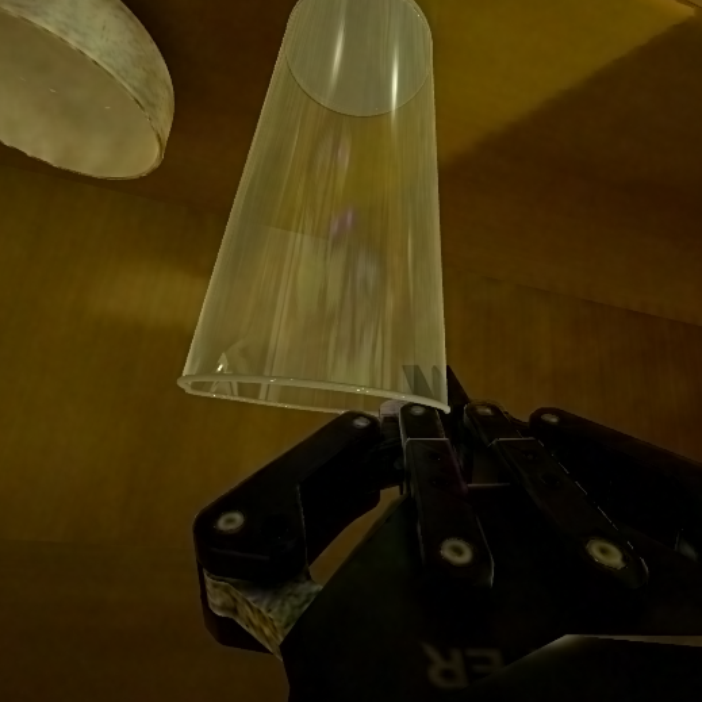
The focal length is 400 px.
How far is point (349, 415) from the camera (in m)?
0.122
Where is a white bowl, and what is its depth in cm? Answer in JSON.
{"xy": [11, 46], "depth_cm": 21.5}
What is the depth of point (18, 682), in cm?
13.8
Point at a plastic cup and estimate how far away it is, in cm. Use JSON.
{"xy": [332, 129], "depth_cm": 13.9}
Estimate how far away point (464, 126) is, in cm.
25.1
